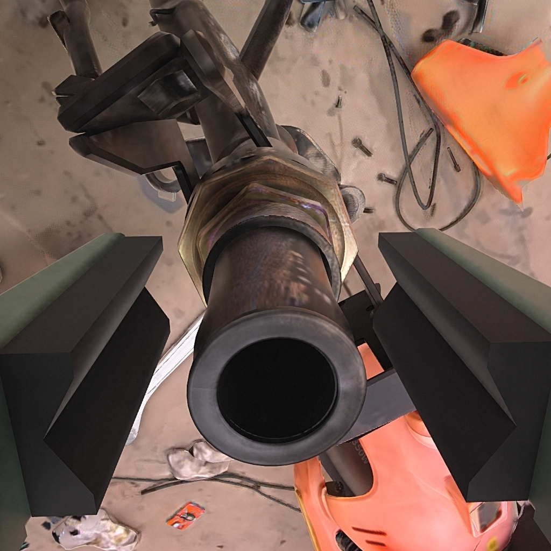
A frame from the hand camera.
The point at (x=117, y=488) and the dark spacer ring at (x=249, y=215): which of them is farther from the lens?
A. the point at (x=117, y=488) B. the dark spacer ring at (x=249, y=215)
A
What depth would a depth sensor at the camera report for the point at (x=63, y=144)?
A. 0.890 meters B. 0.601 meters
B
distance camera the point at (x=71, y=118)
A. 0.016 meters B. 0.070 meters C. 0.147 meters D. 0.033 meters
B
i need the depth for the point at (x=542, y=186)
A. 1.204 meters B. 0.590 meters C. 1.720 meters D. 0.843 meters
D
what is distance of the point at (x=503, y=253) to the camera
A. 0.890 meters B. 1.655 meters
A
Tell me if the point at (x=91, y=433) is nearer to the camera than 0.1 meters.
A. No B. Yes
B
